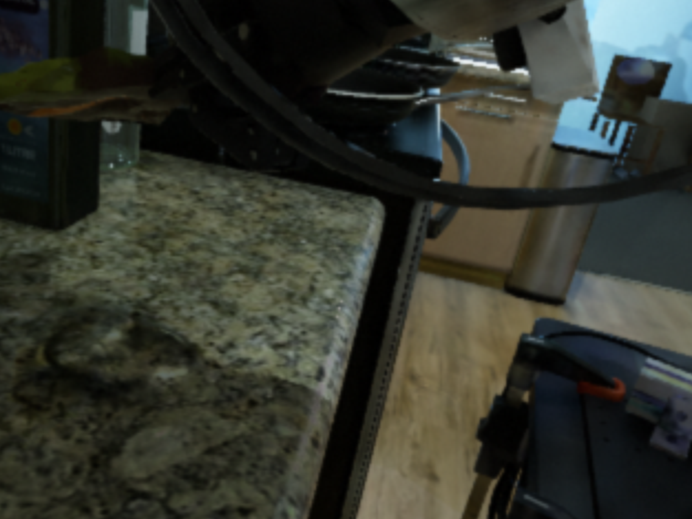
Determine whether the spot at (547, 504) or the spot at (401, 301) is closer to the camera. the spot at (547, 504)
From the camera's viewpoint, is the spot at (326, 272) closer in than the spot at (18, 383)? no
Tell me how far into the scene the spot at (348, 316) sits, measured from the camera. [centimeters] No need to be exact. 49 cm
